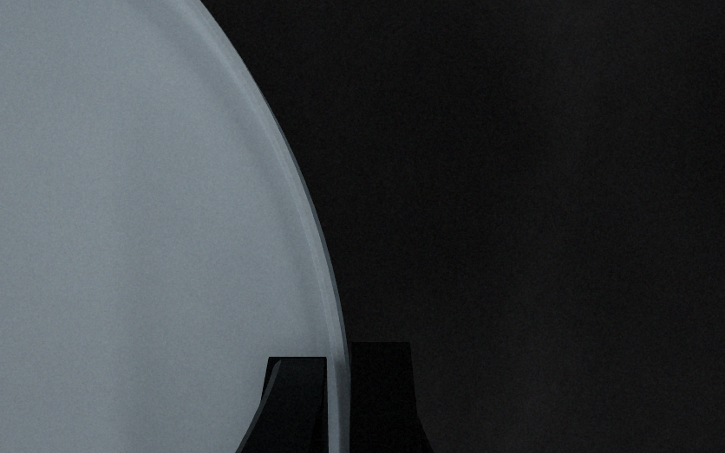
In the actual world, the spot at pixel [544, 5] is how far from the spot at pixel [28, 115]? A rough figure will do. 14cm
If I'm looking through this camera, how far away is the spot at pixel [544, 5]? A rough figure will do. 26cm
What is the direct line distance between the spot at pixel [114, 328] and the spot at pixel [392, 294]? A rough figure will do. 12cm
